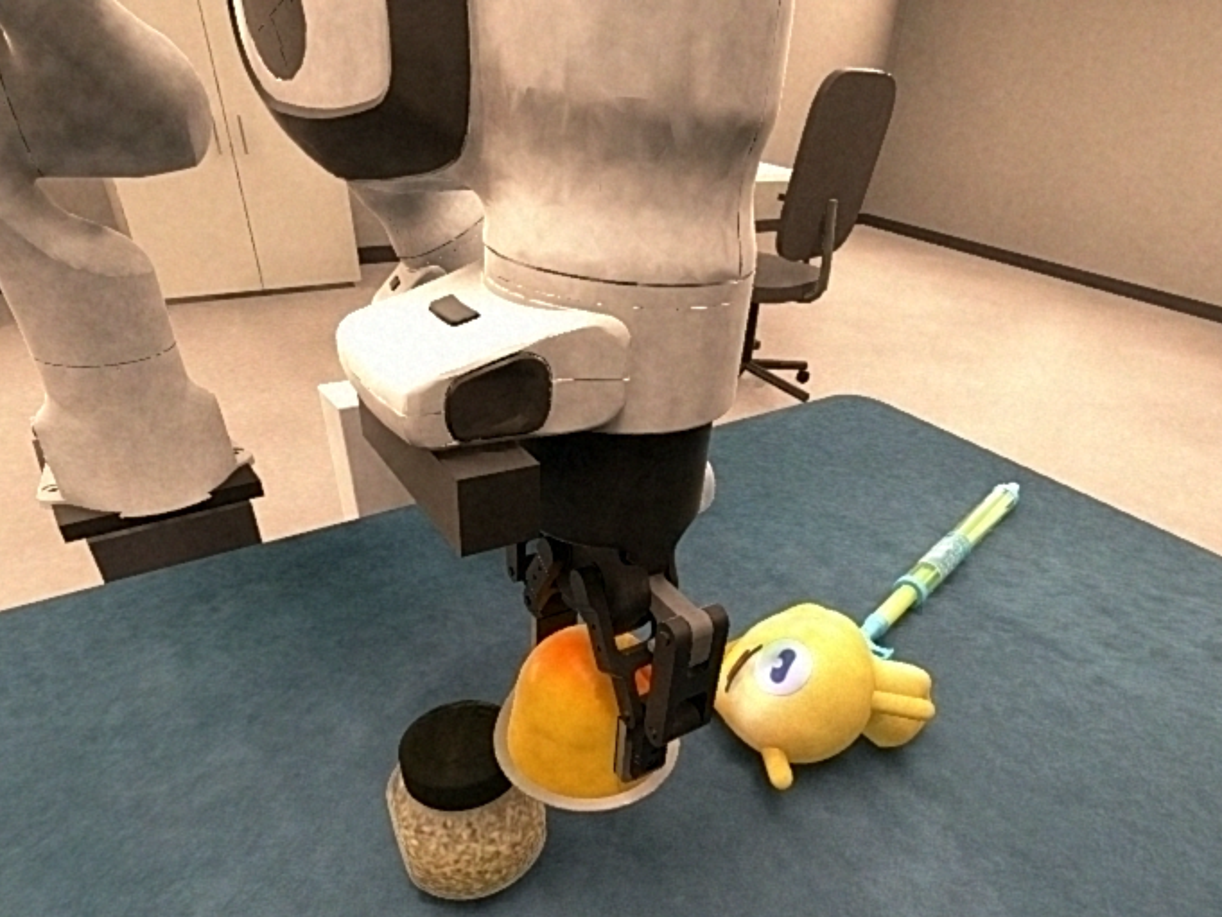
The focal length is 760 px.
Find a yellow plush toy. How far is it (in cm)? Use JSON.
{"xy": [783, 700], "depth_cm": 48.0}
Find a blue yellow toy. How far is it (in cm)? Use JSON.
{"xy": [1002, 497], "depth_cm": 85.3}
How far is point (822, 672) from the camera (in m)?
0.480
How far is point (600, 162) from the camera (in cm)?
19.9
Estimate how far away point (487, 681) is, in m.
0.591
